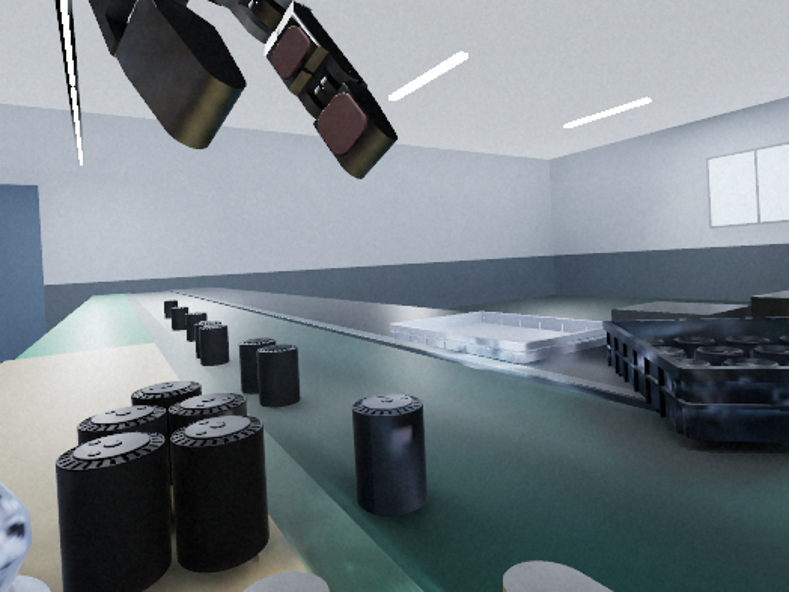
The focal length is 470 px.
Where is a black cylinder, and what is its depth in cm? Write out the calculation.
Pixel: (286, 369)
Edge pixels: (276, 344), (280, 406)
Span in the image = √((280 - 276)² + (406 - 344)²) = 62 px
Physical span ≈ 8.9 cm
Distance = focal length · physical span / span in the image = 470 · 8.9 / 62 = 67.5 cm
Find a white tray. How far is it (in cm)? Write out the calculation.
Pixel: (533, 330)
Edge pixels: (390, 327), (602, 345)
Span in the image = √((602 - 390)² + (345 - 327)²) = 213 px
Physical span ≈ 47.1 cm
Distance = focal length · physical span / span in the image = 470 · 47.1 / 213 = 103.9 cm
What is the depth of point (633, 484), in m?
0.406
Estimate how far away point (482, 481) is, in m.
0.427
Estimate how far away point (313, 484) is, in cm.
41.6
